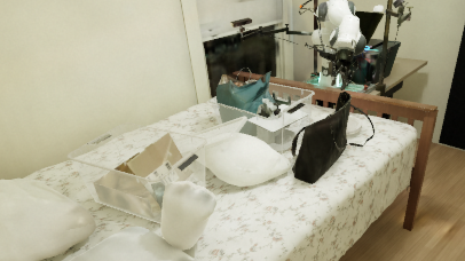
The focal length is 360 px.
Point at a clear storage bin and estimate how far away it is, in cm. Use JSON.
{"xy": [100, 182], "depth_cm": 163.4}
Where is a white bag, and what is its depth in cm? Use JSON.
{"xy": [192, 220], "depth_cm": 127.1}
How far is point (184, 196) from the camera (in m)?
1.294
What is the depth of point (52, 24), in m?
2.029
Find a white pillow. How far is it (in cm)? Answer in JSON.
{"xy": [258, 159], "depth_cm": 174.4}
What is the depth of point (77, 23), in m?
2.112
